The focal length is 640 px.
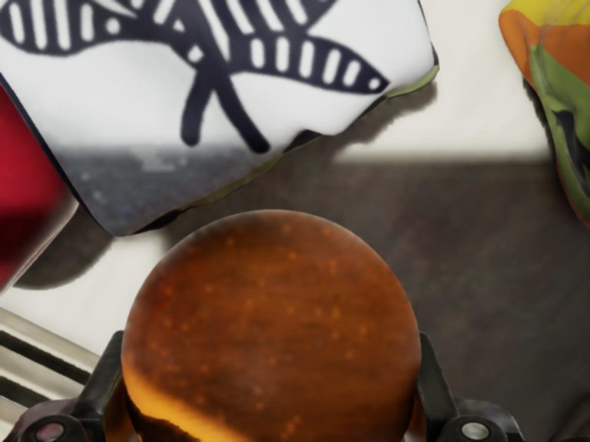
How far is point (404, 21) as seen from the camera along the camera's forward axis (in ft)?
0.39

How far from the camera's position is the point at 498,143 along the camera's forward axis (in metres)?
0.20

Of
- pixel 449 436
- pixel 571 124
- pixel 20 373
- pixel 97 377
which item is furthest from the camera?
pixel 20 373

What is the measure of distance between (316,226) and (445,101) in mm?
78

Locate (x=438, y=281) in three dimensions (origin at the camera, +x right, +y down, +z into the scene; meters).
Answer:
(0.049, 0.021, 0.218)

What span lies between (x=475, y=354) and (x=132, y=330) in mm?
134

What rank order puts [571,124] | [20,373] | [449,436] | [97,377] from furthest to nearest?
[20,373] → [571,124] → [97,377] → [449,436]

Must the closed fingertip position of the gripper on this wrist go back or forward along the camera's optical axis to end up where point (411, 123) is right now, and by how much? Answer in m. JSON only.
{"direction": "forward", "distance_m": 0.029}

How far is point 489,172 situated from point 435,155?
0.02 m

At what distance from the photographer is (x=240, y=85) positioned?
0.392 feet

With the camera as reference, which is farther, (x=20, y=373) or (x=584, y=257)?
(x=584, y=257)

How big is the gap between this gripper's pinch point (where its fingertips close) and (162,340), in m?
0.05

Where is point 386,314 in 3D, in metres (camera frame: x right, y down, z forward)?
(0.019, 0.020, 0.135)

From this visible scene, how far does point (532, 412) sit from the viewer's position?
235mm

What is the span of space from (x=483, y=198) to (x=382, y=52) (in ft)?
0.34

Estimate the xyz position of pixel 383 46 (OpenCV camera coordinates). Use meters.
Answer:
(0.017, -0.033, 0.119)

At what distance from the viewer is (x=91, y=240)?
0.691 ft

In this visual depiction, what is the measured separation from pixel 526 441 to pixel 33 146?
0.656ft

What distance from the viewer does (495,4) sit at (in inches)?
7.47

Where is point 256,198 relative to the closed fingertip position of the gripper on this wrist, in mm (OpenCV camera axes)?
(-7, -43, 36)

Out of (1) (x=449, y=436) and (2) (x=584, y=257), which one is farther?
(2) (x=584, y=257)

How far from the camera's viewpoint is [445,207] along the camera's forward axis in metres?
0.21

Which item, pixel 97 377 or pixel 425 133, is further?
pixel 425 133

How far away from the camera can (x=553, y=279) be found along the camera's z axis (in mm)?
218

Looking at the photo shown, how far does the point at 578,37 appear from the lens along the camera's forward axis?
0.13 meters

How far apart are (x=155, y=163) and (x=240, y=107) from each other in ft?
0.07

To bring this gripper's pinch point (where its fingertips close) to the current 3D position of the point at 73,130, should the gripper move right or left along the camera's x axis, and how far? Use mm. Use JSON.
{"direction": "left", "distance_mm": 36}
